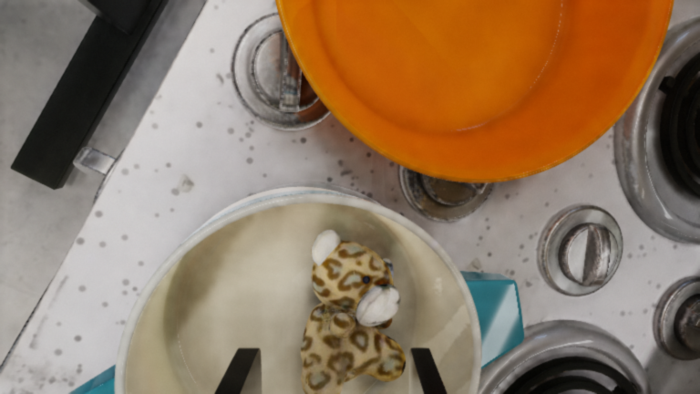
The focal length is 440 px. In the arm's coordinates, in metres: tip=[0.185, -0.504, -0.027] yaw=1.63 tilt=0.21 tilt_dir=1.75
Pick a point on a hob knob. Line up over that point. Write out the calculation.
Hob knob: pixel (591, 244)
Where the gripper would land: (323, 330)
Error right in the image ≈ 0.152 m
Error up in the image ≈ 0.019 m
Image right, in the arm's axes = (cos(yaw), sin(yaw)) = (cos(1.63), sin(1.63)) = (-0.059, 0.998)
Image up, in the arm's axes = (-sin(yaw), cos(yaw)) = (-0.998, -0.059)
Move = error right · image right + error up · image up = 0.152 · (-0.059, 0.998) + 0.019 · (-0.998, -0.059) = (-0.028, 0.151) m
Target = tip + move = (0.185, -0.504) + (-0.028, 0.151) = (0.157, -0.353) m
Distance to move = √((-0.028)² + 0.151²) = 0.154 m
Lined up before the move (within 0.02 m)? 0.154 ≥ 0.02, so no
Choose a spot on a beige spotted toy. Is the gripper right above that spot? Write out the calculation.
Beige spotted toy: pixel (360, 291)
Where the gripper would land: (323, 330)
Error right in the image ≈ 0.015 m
Error up in the image ≈ 0.016 m
Image right, in the arm's axes = (cos(yaw), sin(yaw)) = (cos(1.63), sin(1.63)) = (-0.059, 0.998)
Image up, in the arm's axes = (-sin(yaw), cos(yaw)) = (-0.998, -0.059)
Move = error right · image right + error up · image up = 0.015 · (-0.059, 0.998) + 0.016 · (-0.998, -0.059) = (-0.017, 0.014) m
Target = tip + move = (0.185, -0.504) + (-0.017, 0.014) = (0.168, -0.490) m
Distance to move = √((-0.017)² + 0.014²) = 0.022 m
Lined up (within 0.02 m)? 0.022 ≥ 0.02, so no
